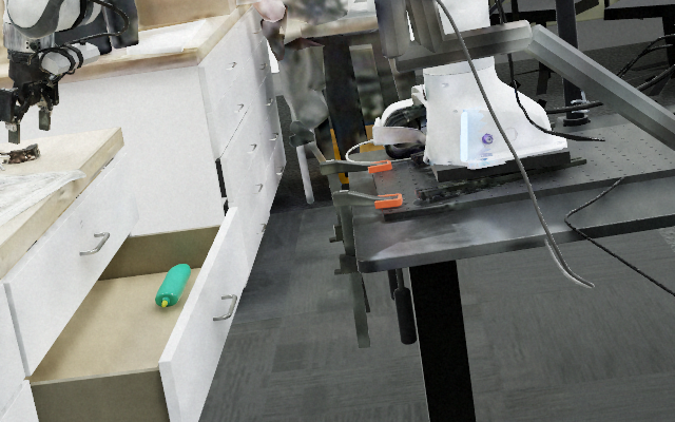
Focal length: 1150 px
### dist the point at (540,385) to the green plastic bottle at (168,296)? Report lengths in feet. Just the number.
3.7

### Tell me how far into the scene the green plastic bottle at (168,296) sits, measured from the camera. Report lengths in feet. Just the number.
6.9

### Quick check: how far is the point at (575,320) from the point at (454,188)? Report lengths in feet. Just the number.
5.2

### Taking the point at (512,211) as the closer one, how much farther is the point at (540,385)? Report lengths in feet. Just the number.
3.9

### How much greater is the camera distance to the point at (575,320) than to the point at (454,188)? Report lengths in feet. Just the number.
4.8

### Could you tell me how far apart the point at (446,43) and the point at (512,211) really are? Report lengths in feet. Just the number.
1.7

